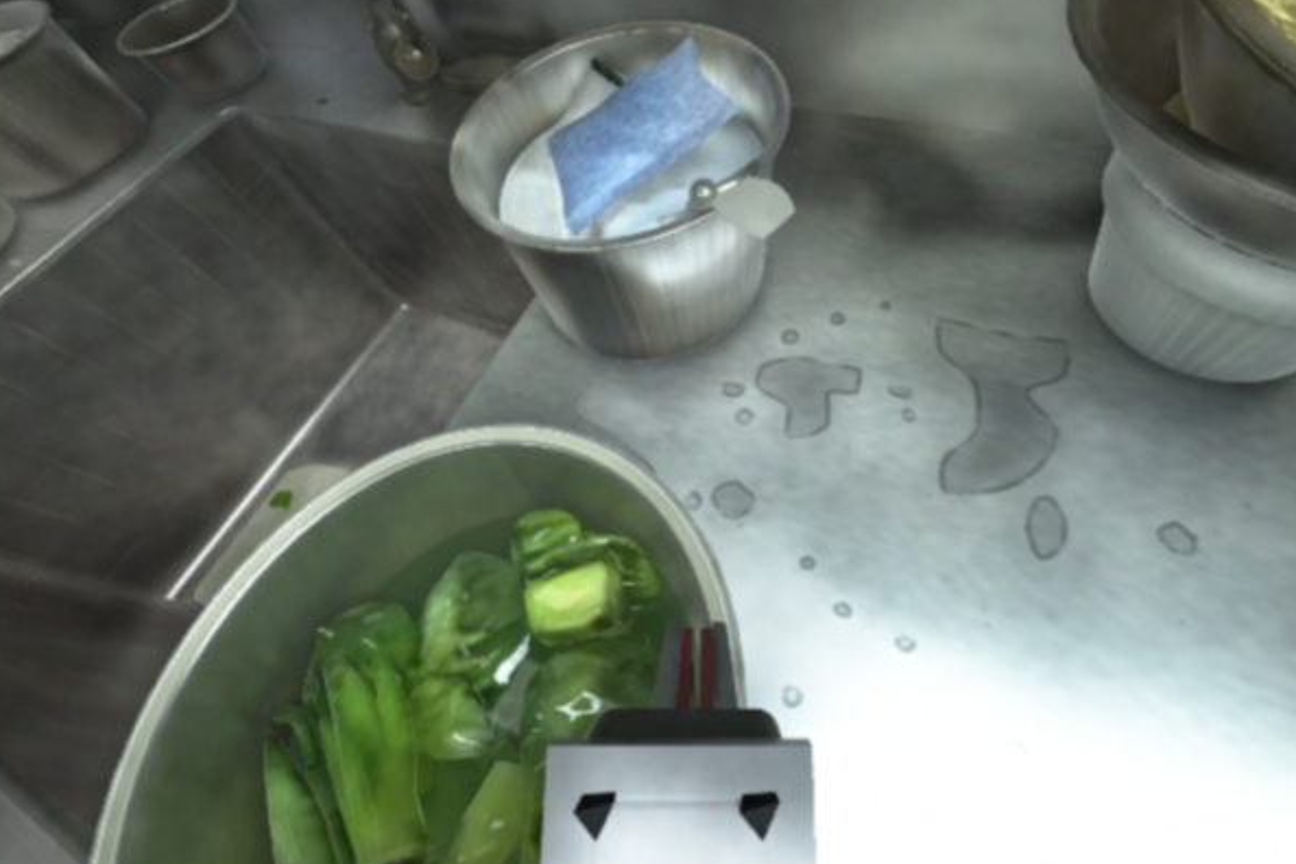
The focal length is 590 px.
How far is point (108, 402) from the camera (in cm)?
63.5
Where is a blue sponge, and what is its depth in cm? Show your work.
Pixel: (668, 118)
Edge pixels: (560, 187), (706, 78)
Apparent size = sqrt((706 - 560)^2 + (187 - 78)^2) = 182 px
True size: about 10.0 cm
Distance = focal length * true size / apparent size = 590 * 10.0 / 182 = 32.4 cm
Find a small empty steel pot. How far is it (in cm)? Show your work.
Pixel: (177, 29)
Edge pixels: (166, 2), (214, 97)
Apparent size = sqrt((214 - 166)^2 + (97 - 2)^2) = 106 px
True size: about 12.8 cm
Distance = focal length * true size / apparent size = 590 * 12.8 / 106 = 71.2 cm
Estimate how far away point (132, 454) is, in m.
0.667
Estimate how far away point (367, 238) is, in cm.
81.7
